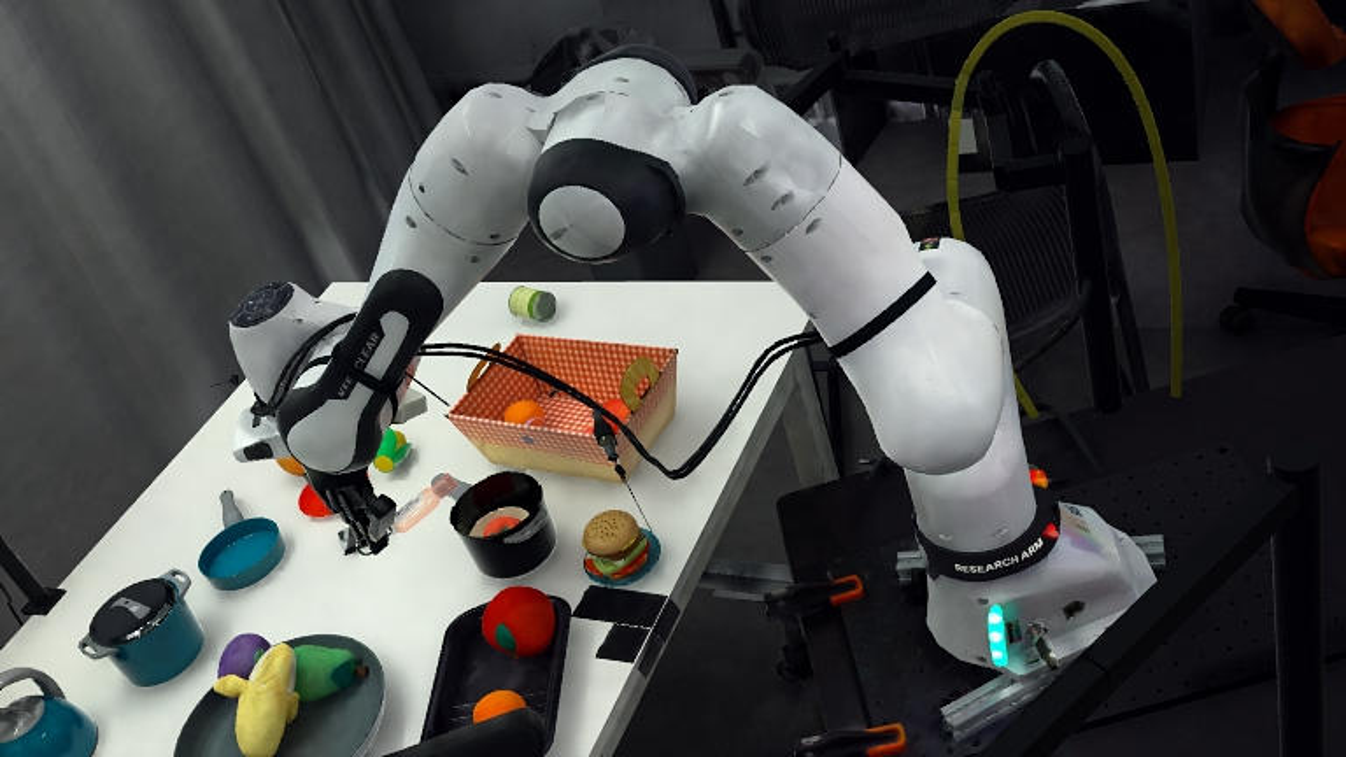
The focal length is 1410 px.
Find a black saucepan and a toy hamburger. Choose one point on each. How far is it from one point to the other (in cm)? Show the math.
Black saucepan: at (514, 549), depth ≈ 166.5 cm
Toy hamburger: at (624, 542), depth ≈ 161.7 cm
Difference across the image ≈ 13.3 cm
Depth difference = 166.5 − 161.7 = 4.8 cm
Distance = √(difference across the image² + depth difference²) = √(13.3² + 4.8²) = 14.1 cm
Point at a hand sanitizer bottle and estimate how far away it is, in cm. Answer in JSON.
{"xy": [417, 509], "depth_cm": 160.4}
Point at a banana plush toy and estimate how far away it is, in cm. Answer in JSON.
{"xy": [258, 738], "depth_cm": 154.4}
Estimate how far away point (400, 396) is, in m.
1.371
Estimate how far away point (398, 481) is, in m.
1.928
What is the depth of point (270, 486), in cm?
200.3
